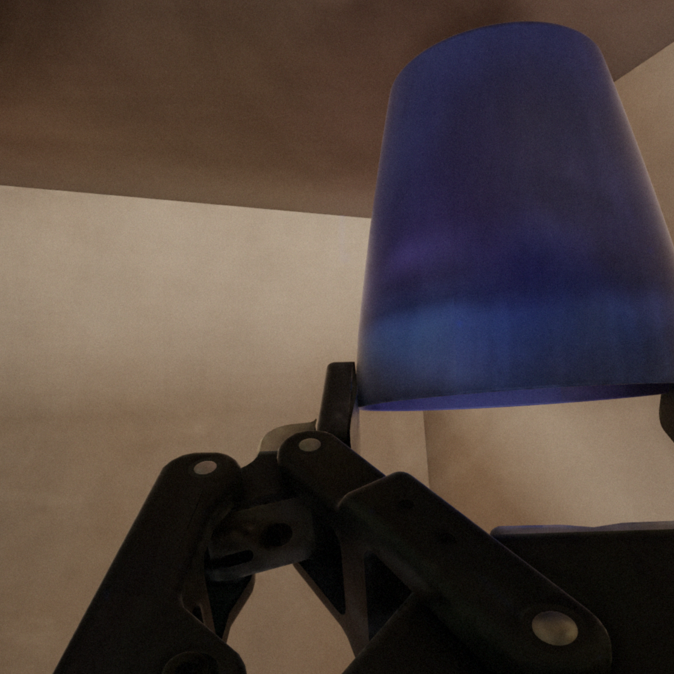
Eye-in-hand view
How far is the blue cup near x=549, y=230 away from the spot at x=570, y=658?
7.6 centimetres or so.
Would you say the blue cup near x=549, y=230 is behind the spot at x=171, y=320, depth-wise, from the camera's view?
No.
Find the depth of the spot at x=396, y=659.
Roughly 7.7 centimetres from the viewpoint.
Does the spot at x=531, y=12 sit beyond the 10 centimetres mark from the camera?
Yes.
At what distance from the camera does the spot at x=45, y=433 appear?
Roughly 26.8 centimetres from the viewpoint.
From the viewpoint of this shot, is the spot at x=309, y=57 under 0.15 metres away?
No.
